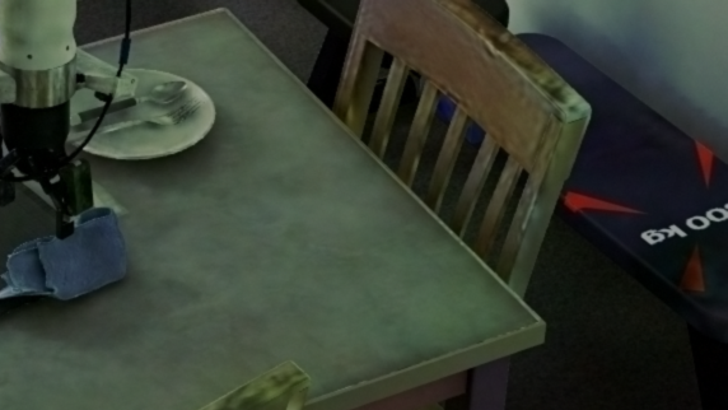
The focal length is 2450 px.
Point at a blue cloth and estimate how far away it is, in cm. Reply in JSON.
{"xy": [73, 269], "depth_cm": 275.6}
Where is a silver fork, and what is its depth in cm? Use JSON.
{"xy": [161, 121], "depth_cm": 303.1}
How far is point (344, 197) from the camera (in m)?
2.94
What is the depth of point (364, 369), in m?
2.69
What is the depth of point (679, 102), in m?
3.86
